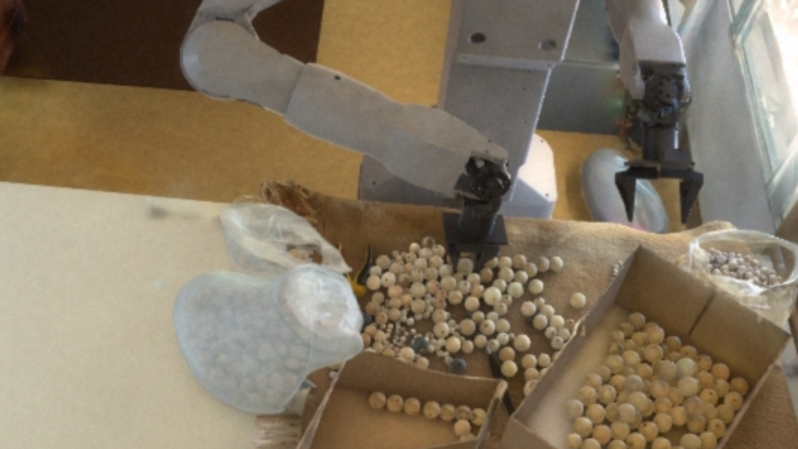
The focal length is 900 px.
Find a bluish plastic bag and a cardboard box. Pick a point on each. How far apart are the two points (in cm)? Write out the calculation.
Bluish plastic bag: pixel (275, 332), depth ~ 127.3 cm
Cardboard box: pixel (341, 440), depth ~ 131.0 cm
Difference across the image ~ 18.6 cm
Depth difference = 131.0 - 127.3 = 3.7 cm
Distance = sqrt(difference across the image**2 + depth difference**2) = sqrt(18.6**2 + 3.7**2) = 19.0 cm
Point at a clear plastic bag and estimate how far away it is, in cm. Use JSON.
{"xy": [266, 241], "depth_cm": 143.4}
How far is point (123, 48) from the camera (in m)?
2.855
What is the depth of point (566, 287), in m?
1.558
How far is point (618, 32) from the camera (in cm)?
164.3
